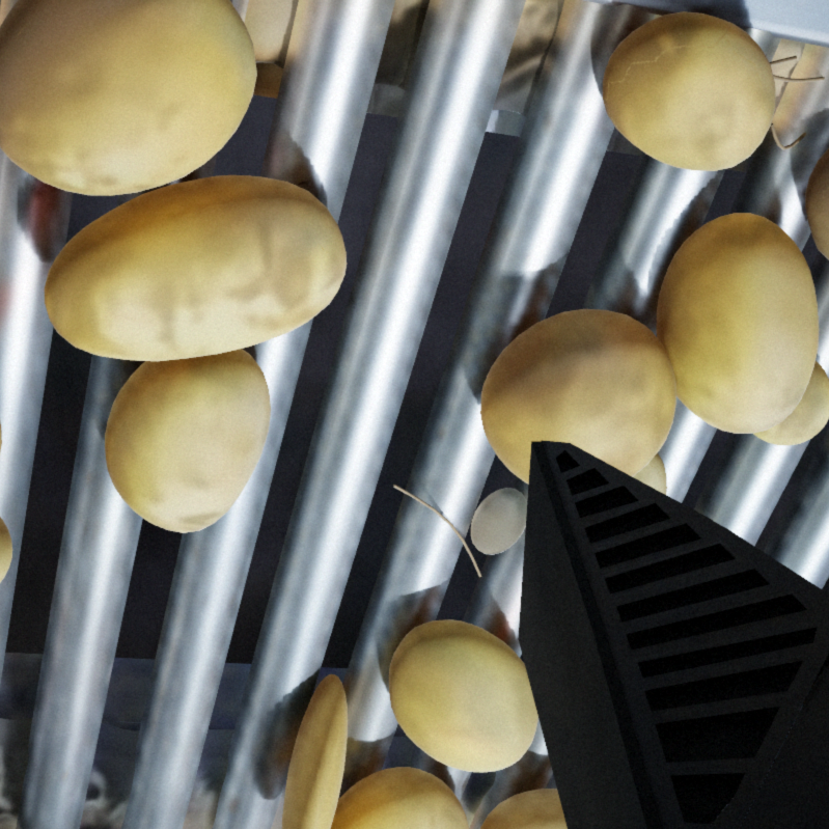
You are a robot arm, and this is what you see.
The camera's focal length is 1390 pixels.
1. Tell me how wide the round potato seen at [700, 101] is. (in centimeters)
Just about 3.9 centimetres.
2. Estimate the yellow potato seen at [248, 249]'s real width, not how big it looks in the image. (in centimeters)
3.9 centimetres, roughly.
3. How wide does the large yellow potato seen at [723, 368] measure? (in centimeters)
About 3.9 centimetres across.
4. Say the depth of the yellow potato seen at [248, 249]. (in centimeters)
It's 30.1 centimetres away.
